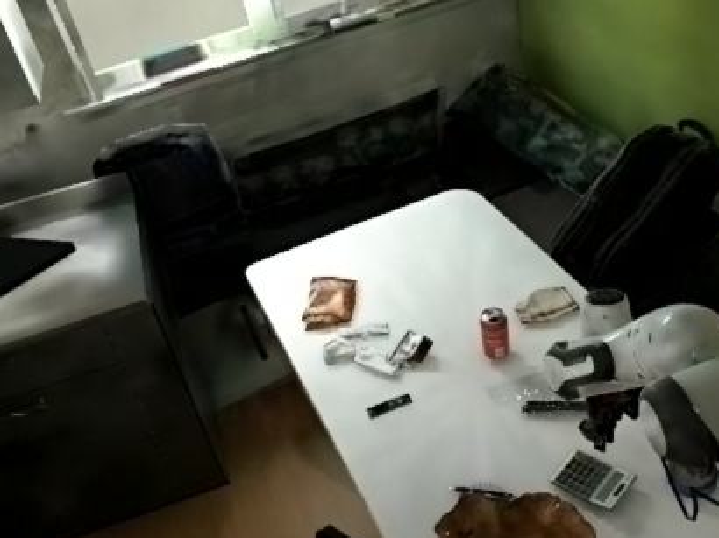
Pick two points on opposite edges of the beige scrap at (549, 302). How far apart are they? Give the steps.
Real size ≈ 14.8 cm
Edges: (518, 315), (569, 294)
Size in pixels = √((569 − 518)² + (315 − 294)²) = 55 px
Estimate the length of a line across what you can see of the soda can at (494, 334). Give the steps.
Real size ≈ 13.1 cm
Edges: (492, 306), (497, 359)
Size in pixels = √((497 − 492)² + (359 − 306)²) = 53 px
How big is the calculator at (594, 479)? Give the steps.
Real size ≈ 13.8 cm
Edges: (562, 464), (624, 494)
Size in pixels = √((624 − 562)² + (494 − 464)²) = 69 px
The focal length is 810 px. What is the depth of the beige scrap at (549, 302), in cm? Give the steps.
Distance from the camera = focal length × real size / size in pixels = 810 × 14.8 / 55 = 218.0 cm
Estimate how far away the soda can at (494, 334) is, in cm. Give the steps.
Distance from the camera = focal length × real size / size in pixels = 810 × 13.1 / 53 = 200.2 cm
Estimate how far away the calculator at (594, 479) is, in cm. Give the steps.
Distance from the camera = focal length × real size / size in pixels = 810 × 13.8 / 69 = 162.0 cm
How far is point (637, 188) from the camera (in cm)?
222.6
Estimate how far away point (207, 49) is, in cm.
287.0
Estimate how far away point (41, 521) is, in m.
2.454
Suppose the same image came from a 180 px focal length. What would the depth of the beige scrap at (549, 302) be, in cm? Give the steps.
Distance from the camera = focal length × real size / size in pixels = 180 × 14.8 / 55 = 48.4 cm
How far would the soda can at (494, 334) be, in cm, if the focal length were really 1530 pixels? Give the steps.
Distance from the camera = focal length × real size / size in pixels = 1530 × 13.1 / 53 = 378.2 cm
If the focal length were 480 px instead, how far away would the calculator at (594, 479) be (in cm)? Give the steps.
Distance from the camera = focal length × real size / size in pixels = 480 × 13.8 / 69 = 96.0 cm
